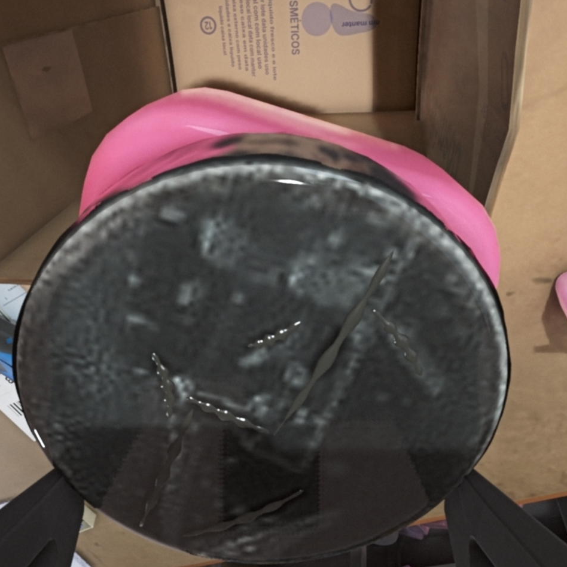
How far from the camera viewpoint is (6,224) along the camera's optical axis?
8.26 inches

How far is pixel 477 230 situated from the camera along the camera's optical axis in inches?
4.18

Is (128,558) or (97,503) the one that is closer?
(97,503)

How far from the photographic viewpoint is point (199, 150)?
89mm

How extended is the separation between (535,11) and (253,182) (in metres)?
0.328

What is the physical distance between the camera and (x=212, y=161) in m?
0.081

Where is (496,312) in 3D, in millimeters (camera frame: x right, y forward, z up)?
(36, 92, -5)

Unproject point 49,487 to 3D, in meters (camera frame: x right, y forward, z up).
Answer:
(-0.045, 0.102, -0.039)

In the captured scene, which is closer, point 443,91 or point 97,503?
point 97,503

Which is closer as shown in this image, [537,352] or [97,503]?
[97,503]

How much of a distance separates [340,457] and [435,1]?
26.8cm

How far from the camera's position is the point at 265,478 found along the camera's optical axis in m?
0.107

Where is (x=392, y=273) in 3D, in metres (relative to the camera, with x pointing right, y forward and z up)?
(0.018, 0.087, 0.002)

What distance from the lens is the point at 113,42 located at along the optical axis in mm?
292

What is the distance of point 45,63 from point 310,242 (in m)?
0.206

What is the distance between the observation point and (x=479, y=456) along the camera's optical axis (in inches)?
4.18

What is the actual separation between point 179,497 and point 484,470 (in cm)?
49.5

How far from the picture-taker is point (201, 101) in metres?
0.105

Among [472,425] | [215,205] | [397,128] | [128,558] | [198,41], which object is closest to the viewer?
[215,205]

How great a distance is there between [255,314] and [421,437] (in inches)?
1.63

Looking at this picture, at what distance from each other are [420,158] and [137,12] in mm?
267

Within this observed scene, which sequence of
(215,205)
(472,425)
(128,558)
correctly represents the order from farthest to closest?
(128,558)
(472,425)
(215,205)

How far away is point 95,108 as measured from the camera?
27.5 cm
